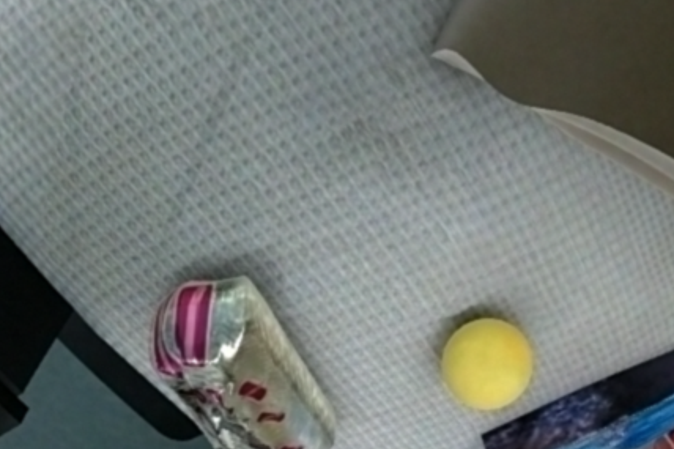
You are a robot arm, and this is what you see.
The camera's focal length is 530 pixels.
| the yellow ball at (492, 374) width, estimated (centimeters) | 6.0 |
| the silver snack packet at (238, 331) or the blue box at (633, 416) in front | silver snack packet |
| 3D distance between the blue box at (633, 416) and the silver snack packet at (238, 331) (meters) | 0.313 |
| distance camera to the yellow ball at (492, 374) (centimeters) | 32.0 |
